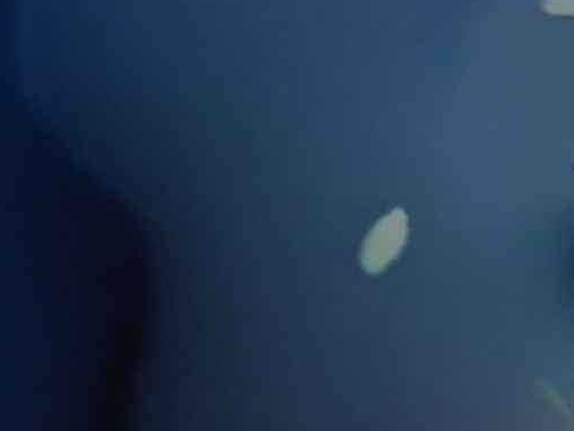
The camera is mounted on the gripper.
Q1. Guess how far the spot at (x=191, y=309) is from the lens. Reply in plain English.
A1. The camera sees the spot at (x=191, y=309) at a depth of 22.3 centimetres.

Q2. What's the 3D distance the spot at (x=246, y=305) to the spot at (x=191, y=309)? Reply in plain English.
A2. distance from the spot at (x=246, y=305) to the spot at (x=191, y=309) is roughly 1.2 centimetres

Q3. depth from camera for the spot at (x=555, y=309)
Reply in plain English.
A3. The camera is separated from the spot at (x=555, y=309) by 22.4 centimetres.

